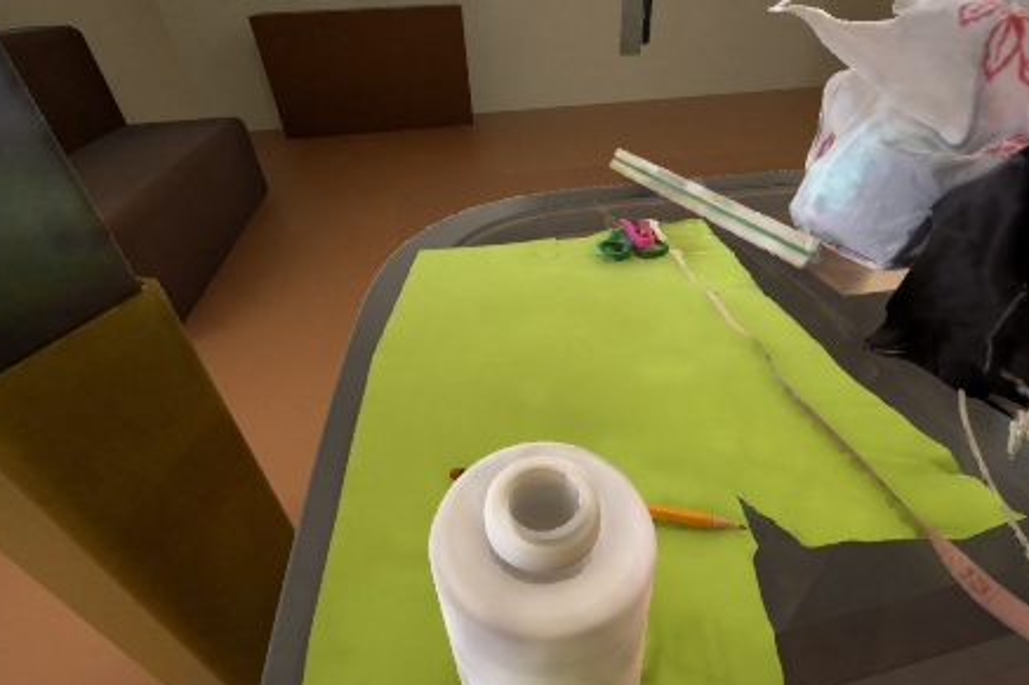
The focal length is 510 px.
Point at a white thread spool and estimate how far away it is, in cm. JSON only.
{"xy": [575, 603], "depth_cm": 9.6}
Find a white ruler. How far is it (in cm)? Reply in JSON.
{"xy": [726, 213], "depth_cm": 51.2}
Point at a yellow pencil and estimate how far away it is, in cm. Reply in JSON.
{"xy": [681, 516], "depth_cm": 23.4}
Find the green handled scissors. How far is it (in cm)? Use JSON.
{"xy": [618, 243], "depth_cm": 46.7}
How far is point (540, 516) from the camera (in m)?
0.12
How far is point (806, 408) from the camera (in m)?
0.29
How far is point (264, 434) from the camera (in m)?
1.34
